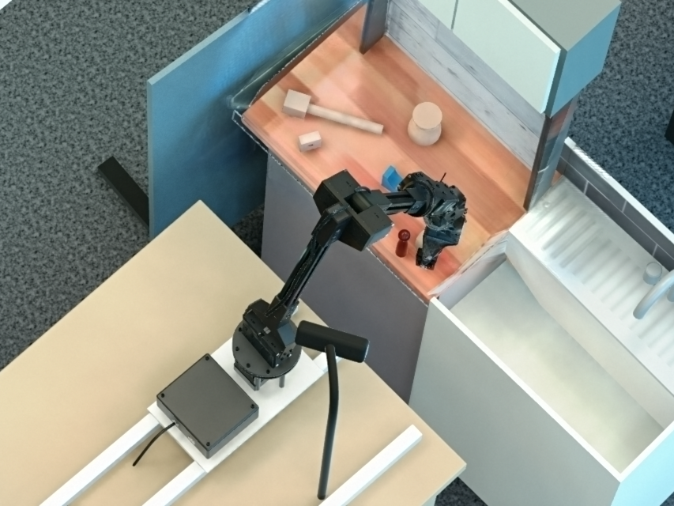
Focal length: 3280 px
Operator: What's the as-the-crow-flies distance from the beige container at [427, 117] to the beige wooden toy at [295, 107]?
Robot: 0.18 metres
Operator: Please verify whether the lens is less than 7 metres from point [670, 9]. Return a boolean.
Robot: true
Operator: Which of point [596, 478] and point [619, 109] is at the greater distance from the camera?
Robot: point [619, 109]
